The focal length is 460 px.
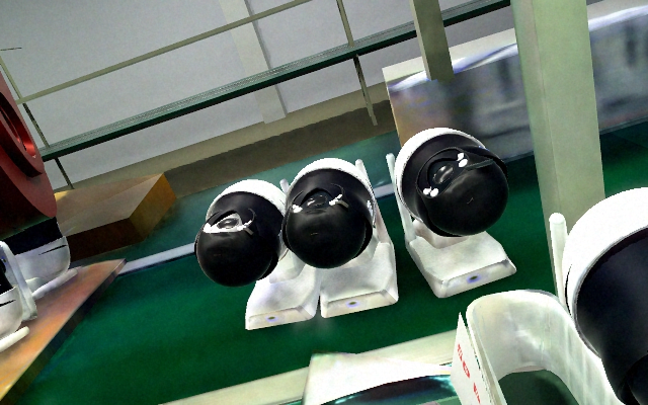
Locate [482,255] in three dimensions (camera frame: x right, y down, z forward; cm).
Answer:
(17.7, 5.9, 51.2)

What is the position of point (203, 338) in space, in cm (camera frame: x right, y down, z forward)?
(-15.3, 17.2, 57.8)

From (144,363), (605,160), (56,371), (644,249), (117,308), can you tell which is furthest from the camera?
(117,308)

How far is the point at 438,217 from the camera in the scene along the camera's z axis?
0.423 m

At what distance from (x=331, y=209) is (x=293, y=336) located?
6.96 inches

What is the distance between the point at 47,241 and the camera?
31.61 inches

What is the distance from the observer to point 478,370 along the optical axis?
306 millimetres

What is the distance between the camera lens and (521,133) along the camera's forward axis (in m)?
0.759

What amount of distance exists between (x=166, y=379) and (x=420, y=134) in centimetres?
39.7

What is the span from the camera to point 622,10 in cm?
79.2

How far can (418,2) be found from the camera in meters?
0.685

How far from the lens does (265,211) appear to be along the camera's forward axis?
1.661 ft

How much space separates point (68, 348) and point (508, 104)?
30.34 inches

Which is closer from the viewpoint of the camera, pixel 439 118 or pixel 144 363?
pixel 144 363

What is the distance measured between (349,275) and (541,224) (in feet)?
0.809

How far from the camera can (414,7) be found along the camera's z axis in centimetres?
68.8

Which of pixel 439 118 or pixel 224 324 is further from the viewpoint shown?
pixel 439 118
